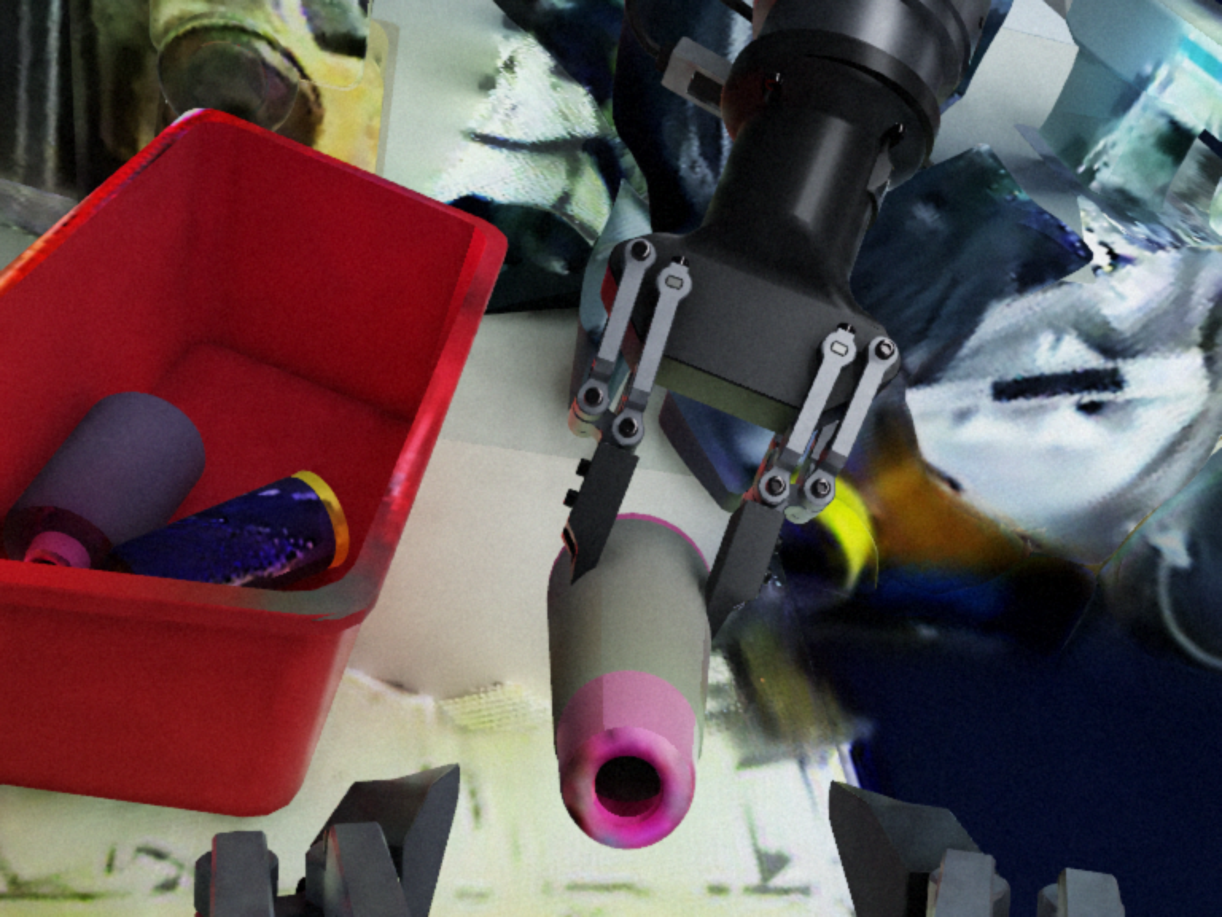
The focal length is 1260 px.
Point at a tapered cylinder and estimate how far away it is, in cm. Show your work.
Position in the image: (603, 626)
Edges: (550, 683), (708, 679)
Size in the image = sqrt((708 - 550)**2 + (683 - 679)**2) = 158 px
Real size ~ 3.8 cm
Distance from the camera = focal length * real size / size in the image = 1260 * 3.8 / 158 = 30.3 cm
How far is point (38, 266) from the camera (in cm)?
58.8
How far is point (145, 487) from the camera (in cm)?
62.6
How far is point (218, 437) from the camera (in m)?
0.741
